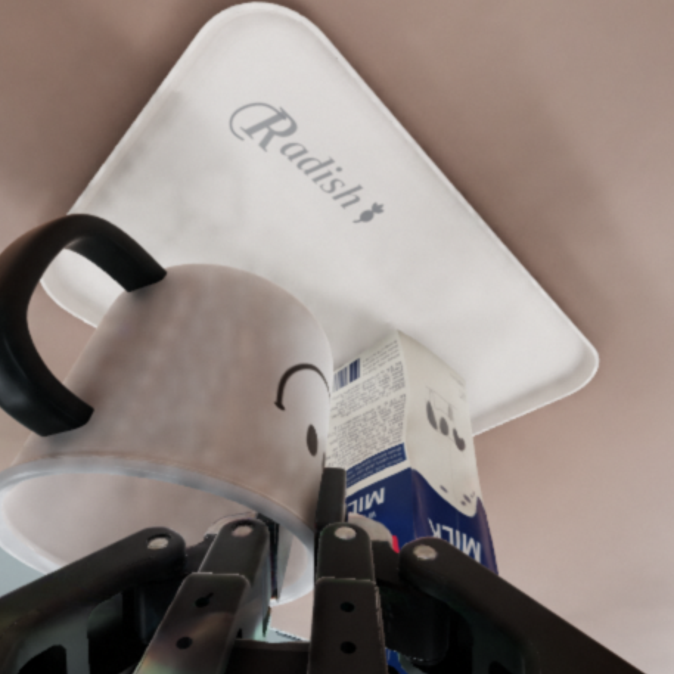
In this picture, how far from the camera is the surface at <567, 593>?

0.664 meters.

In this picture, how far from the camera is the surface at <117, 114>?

0.232 meters.

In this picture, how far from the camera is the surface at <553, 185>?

0.249 meters.

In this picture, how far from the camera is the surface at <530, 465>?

0.439 meters.

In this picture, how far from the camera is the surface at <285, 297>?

0.169 meters.

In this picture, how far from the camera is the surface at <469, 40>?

0.205 meters.

